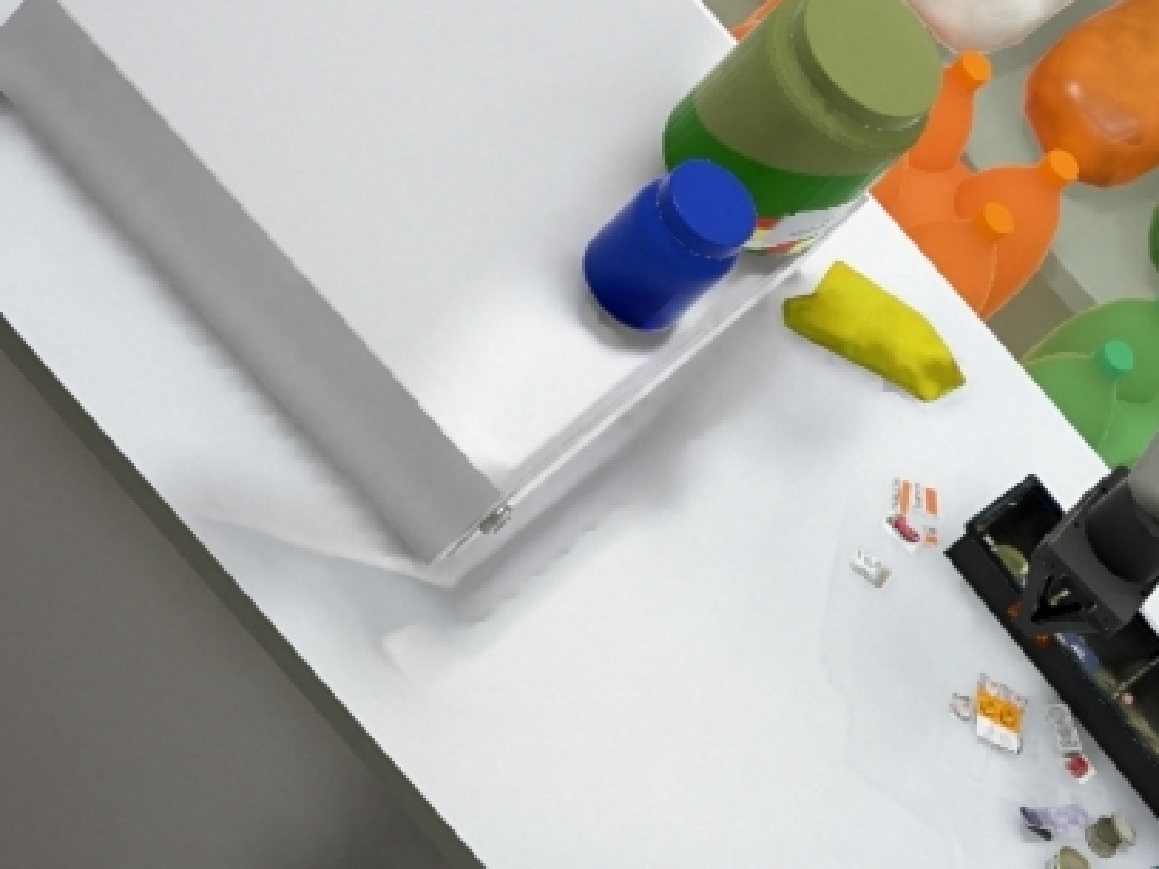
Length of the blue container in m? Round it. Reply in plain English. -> close to 0.1 m
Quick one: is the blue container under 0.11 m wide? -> yes
